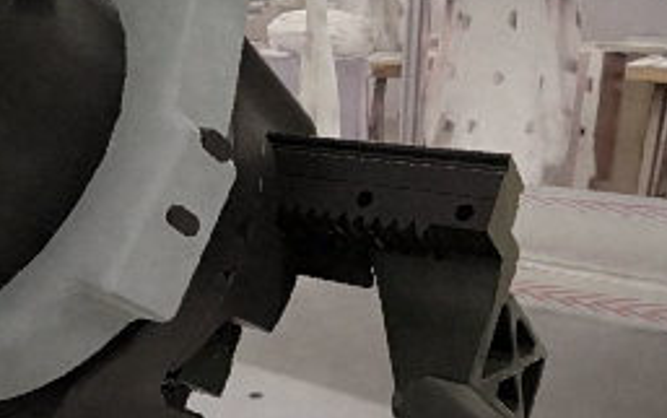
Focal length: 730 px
<question>The point at (x=40, y=302): more than 170 millimeters from the lens or not? Return JSON.</question>
<answer>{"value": false}</answer>
<question>how far away is the point at (x=445, y=276) from the camera in this shot
Give it in mm. Return JSON.</question>
<answer>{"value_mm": 98}</answer>
<question>what is distance of the point at (x=637, y=242) to the camera
Give it in mm. Return JSON.</question>
<answer>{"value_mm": 436}</answer>
<question>From where this photo was taken, how far away is the point at (x=416, y=258) in mm? Return JSON.</question>
<answer>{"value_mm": 101}</answer>
<question>Check whether the distance from the camera to the point at (x=442, y=336) exceeds 200 millimeters. Return JSON.</question>
<answer>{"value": false}</answer>
<question>From the camera's point of view, is the point at (x=42, y=162) or the point at (x=336, y=294) farther away? Return JSON.</question>
<answer>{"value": "point at (x=336, y=294)"}</answer>
<question>How far apart, point to point, are the point at (x=445, y=276) and the point at (x=416, y=258) in mm? Return JSON.</question>
<answer>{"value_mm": 5}</answer>
